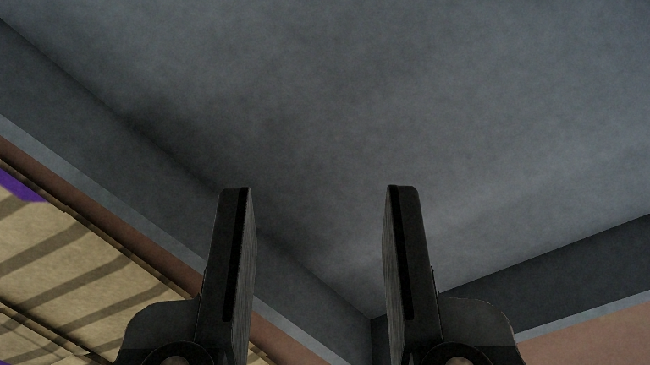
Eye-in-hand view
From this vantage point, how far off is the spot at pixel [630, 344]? About 33.7cm
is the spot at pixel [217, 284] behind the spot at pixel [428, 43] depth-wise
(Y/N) N
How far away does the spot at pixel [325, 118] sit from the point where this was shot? About 22.0cm
